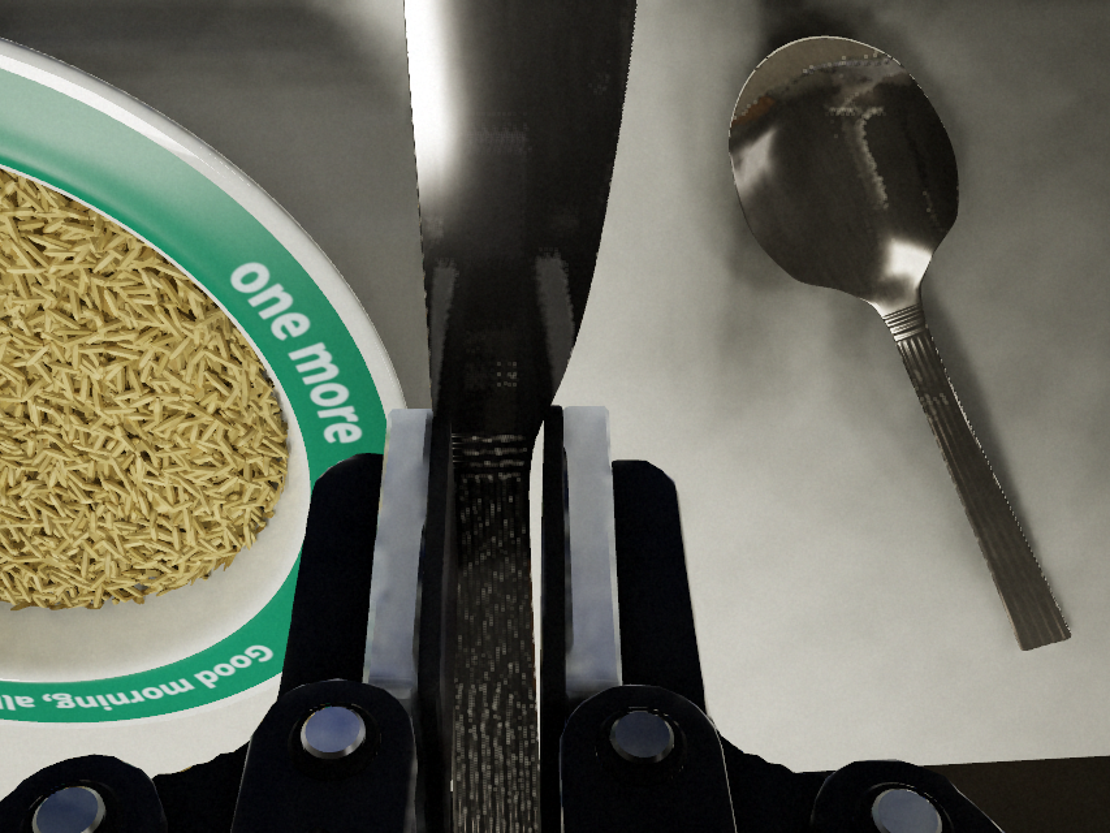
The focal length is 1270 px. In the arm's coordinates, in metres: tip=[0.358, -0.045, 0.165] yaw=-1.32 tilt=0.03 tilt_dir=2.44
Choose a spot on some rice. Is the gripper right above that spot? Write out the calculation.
Rice: pixel (152, 508)
Going straight down, the gripper lands at: (522, 28)
Gap right in the image ≈ -0.075 m
Gap up in the image ≈ -0.087 m
Image right, in the arm's axes = (cos(yaw), sin(yaw)) = (cos(-1.32), sin(-1.32)) = (0.248, -0.969)
Image up, in the arm's axes = (-sin(yaw), cos(yaw)) = (0.969, 0.248)
Move = gap right × image right + gap up × image up = -0.075 × (0.248, -0.969) + (-0.087) × (0.969, 0.248) = (-0.103, 0.051) m
New position = tip + move = (0.358, -0.045) + (-0.103, 0.051) = (0.255, 0.006) m
Distance to move = √((-0.103)² + 0.051²) = 0.115 m
Lined up (within 0.02 m)? 0.115 ≥ 0.02, so no
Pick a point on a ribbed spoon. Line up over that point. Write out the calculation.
Ribbed spoon: pixel (859, 182)
Going straight down, the gripper lands at: (522, 28)
Gap right in the image ≈ 0.063 m
Gap up in the image ≈ -0.029 m
Image right, in the arm's axes = (cos(yaw), sin(yaw)) = (cos(-1.32), sin(-1.32)) = (0.248, -0.969)
Image up, in the arm's axes = (-sin(yaw), cos(yaw)) = (0.969, 0.248)
Move = gap right × image right + gap up × image up = 0.063 × (0.248, -0.969) + (-0.029) × (0.969, 0.248) = (-0.012, -0.068) m
New position = tip + move = (0.358, -0.045) + (-0.012, -0.068) = (0.346, -0.113) m
Distance to move = √((-0.012)² + (-0.068)²) = 0.069 m
Lined up already (within 0.02 m)? 0.069 ≥ 0.02, so no
